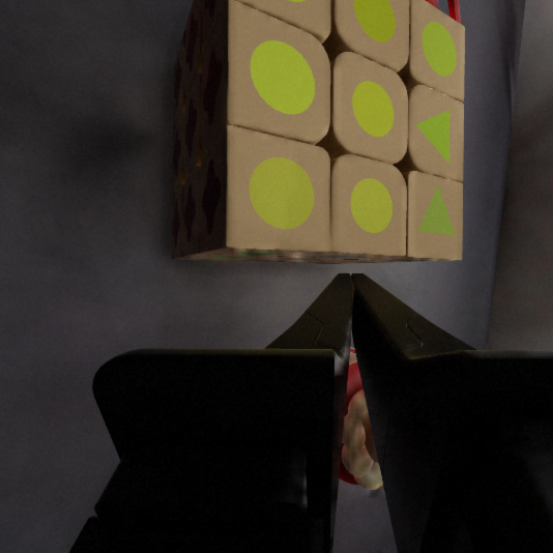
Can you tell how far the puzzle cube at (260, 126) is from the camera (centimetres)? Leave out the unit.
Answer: 8.2
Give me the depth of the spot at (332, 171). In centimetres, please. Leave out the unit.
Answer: 9.1
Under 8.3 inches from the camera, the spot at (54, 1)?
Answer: yep
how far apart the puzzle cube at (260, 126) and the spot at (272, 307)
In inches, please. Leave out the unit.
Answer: 4.4
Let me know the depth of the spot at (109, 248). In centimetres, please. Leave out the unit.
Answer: 15.1
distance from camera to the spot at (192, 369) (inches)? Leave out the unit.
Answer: 1.6
